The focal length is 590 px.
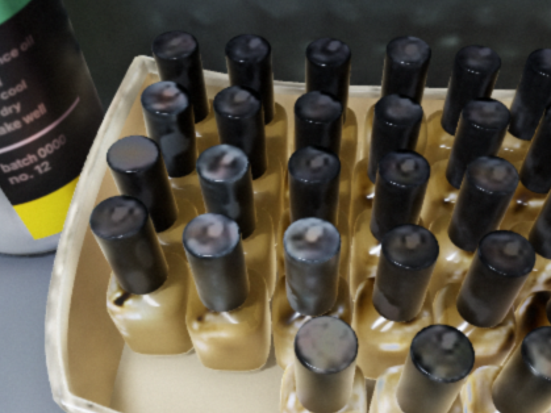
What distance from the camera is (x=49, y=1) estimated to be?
193 mm

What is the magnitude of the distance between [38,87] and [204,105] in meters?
0.057

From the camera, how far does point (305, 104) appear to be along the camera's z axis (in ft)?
0.628

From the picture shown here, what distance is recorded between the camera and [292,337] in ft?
0.580

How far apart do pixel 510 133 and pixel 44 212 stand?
0.175m

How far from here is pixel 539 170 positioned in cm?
19.5

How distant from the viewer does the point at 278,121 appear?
0.762 ft

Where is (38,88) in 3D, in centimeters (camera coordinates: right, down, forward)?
(-7.2, -3.5, 19.6)

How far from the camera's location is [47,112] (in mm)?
202

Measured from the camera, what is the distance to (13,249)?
0.235 metres

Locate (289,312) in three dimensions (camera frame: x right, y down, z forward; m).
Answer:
(0.005, 0.033, 0.178)

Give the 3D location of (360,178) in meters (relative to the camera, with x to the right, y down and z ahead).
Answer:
(0.031, -0.009, 0.212)

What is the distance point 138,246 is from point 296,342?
55 mm

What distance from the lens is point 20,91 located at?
0.626 ft

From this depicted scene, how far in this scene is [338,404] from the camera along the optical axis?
0.492 feet

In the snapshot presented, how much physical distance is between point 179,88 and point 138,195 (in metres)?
0.038
